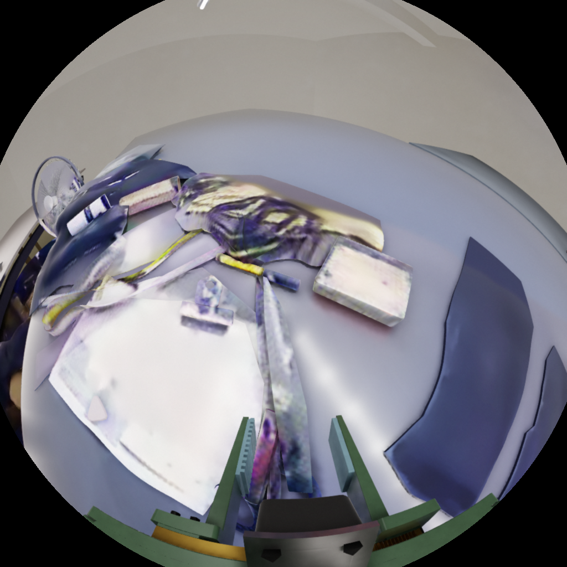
Compare the yellow marker pen seen at x=219, y=257 with the small box seen at x=360, y=281: which one is closer to the camera?
A: the yellow marker pen
B: the small box
Answer:
B
the blue handled scissors seen at x=279, y=413 vs the long thin strip seen at x=89, y=274, which is further away
A: the blue handled scissors
B: the long thin strip
Answer:
B
What's the range from the camera to the dark flat sheet seen at x=437, y=450?
A: 31 millimeters
B: 61 millimeters
C: 119 millimeters
Answer:
C
Report the point-to-point distance between the dark flat sheet seen at x=437, y=450 and the blue handled scissors seen at x=279, y=413.
A: 81 millimeters
B: 678 millimeters
C: 164 millimeters
D: 334 millimeters
Answer:
C
For the log: distance between the long thin strip seen at x=89, y=274 and the spot at x=114, y=269?
A: 49 millimeters
B: 32 millimeters
Answer:
A
